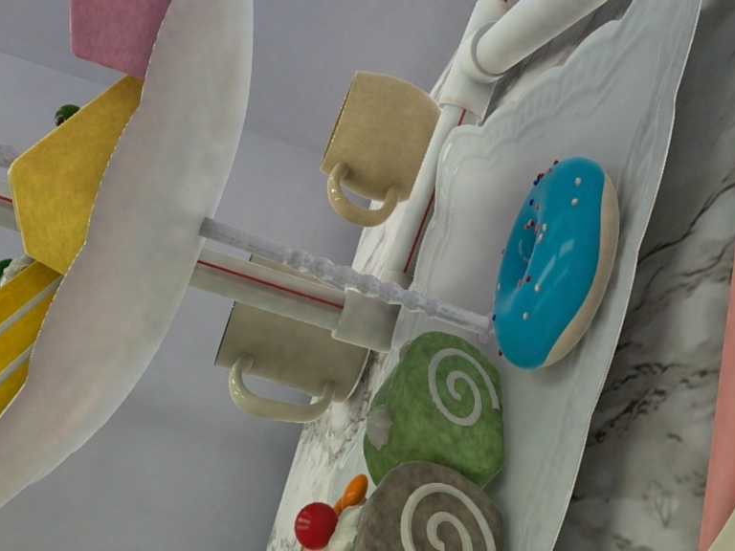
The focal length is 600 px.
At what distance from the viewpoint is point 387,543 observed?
0.153 meters

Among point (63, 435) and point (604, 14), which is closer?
point (63, 435)

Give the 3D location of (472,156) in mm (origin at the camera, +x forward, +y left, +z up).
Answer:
(340, -60, 68)

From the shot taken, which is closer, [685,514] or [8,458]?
[685,514]

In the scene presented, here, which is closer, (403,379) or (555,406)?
(555,406)

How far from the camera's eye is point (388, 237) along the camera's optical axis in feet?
2.006

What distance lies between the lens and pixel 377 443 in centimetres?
20.6

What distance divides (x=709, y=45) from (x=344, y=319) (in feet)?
0.832

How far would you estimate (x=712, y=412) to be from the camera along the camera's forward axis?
0.425ft

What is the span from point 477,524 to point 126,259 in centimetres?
12.1

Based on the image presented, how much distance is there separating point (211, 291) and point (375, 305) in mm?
101

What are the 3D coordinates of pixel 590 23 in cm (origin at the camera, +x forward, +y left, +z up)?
(28.1, -10.6, 12.0)

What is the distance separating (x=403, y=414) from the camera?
0.198m

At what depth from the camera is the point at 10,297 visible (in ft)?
0.570

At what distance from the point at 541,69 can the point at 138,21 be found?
0.234 m

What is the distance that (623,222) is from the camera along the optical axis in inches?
6.51

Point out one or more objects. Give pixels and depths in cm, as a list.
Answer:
- tan mug (392, 146): 45.9 cm
- blue donut (561, 247): 15.7 cm

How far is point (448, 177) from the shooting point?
1.199ft
